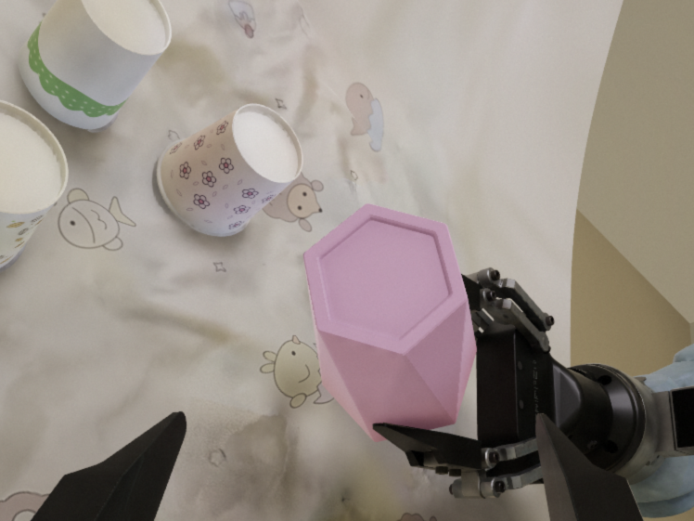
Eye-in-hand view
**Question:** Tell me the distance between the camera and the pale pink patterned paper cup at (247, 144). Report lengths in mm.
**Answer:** 417 millimeters

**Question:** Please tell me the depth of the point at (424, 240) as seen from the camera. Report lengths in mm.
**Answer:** 209 millimeters

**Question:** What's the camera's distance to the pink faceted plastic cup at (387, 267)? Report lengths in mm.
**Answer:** 206 millimeters

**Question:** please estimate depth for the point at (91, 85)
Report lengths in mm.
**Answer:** 385 millimeters

